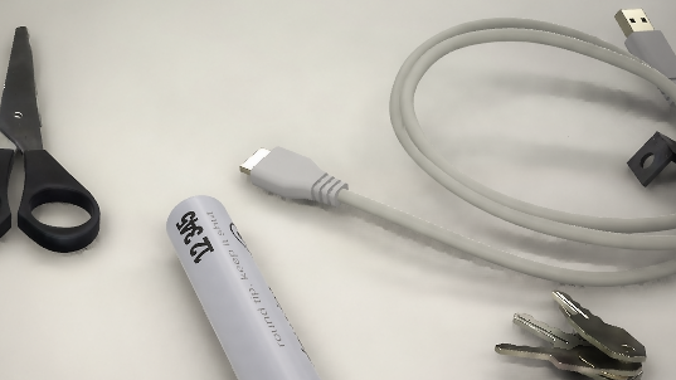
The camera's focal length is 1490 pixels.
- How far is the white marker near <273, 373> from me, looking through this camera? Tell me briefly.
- Its depth is about 38 centimetres.
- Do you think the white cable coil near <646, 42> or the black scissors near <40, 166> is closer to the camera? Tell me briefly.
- The black scissors is closest.
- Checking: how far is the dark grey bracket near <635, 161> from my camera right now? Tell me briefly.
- I'd estimate 52 centimetres.
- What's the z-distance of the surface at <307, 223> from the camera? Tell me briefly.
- Close to 47 centimetres.
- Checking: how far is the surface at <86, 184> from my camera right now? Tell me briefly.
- Around 48 centimetres.
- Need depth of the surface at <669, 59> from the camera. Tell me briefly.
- That's 56 centimetres.
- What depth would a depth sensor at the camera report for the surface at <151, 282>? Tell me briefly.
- The camera is 43 centimetres from the surface at <151, 282>.
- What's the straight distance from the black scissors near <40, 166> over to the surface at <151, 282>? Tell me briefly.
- It's about 6 centimetres.
